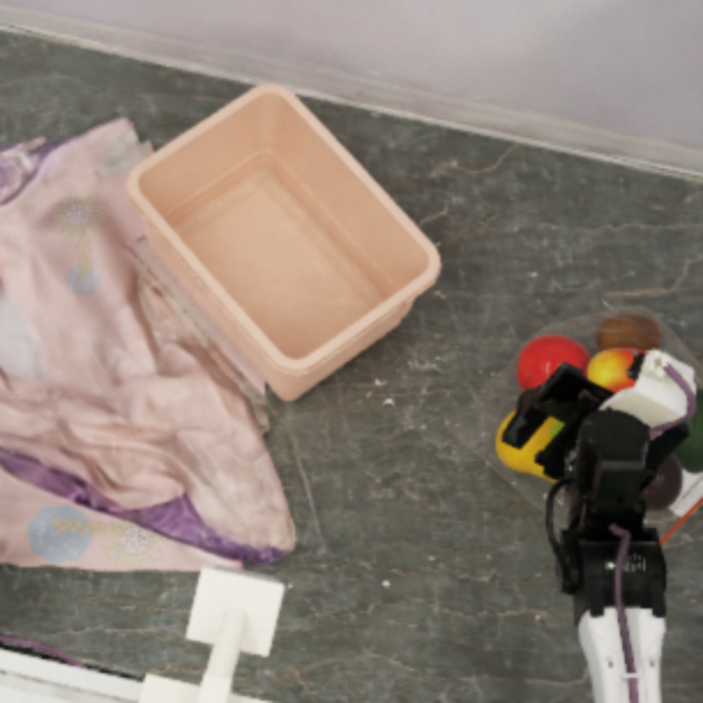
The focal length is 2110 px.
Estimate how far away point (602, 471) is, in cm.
173.7
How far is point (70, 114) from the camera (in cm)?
242.5
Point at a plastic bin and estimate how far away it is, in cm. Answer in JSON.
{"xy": [305, 245], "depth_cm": 236.1}
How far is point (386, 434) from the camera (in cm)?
226.6
